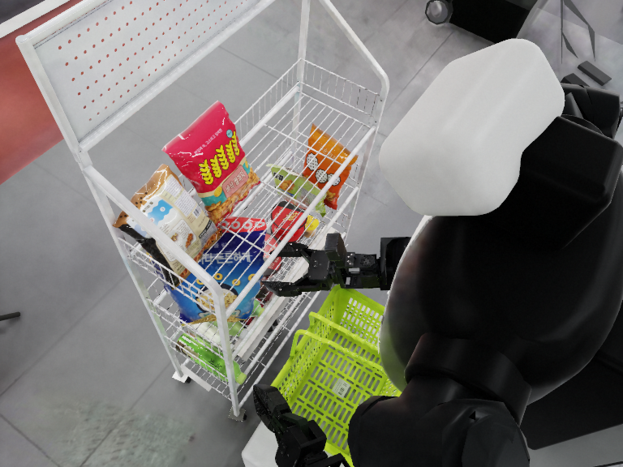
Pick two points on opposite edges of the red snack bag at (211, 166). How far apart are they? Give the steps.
True span ~ 14.2 cm
Edge pixels: (189, 182), (240, 146)
Span in the image = sqrt((240 - 189)**2 + (182 - 146)**2) = 62 px
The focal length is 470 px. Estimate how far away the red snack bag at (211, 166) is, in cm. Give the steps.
Distance = focal length * true span / span in the image = 470 * 14.2 / 62 = 107.6 cm
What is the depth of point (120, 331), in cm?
184.2
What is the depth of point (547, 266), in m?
0.421
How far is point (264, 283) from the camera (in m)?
1.115
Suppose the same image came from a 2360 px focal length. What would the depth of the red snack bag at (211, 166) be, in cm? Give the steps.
Distance = focal length * true span / span in the image = 2360 * 14.2 / 62 = 540.5 cm
